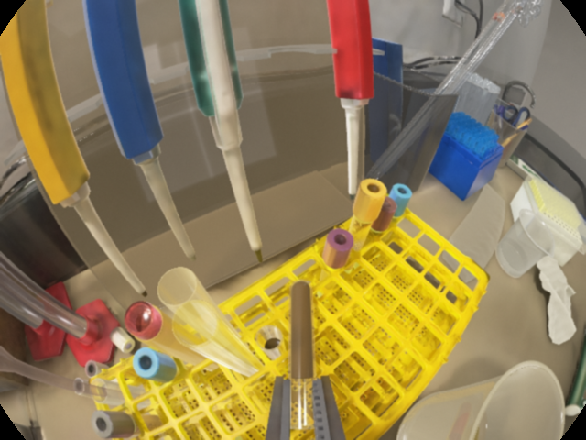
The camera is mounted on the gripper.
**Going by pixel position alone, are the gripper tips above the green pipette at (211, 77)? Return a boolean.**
false

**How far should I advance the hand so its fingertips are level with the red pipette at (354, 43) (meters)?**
0.043 meters

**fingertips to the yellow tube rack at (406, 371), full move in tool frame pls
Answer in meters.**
0.069 meters right; 0.025 meters down; 0.028 meters forward

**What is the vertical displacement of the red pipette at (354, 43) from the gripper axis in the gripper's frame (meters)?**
0.180 meters up

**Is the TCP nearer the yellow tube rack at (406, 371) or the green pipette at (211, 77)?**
the yellow tube rack

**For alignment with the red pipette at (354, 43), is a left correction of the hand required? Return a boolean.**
false

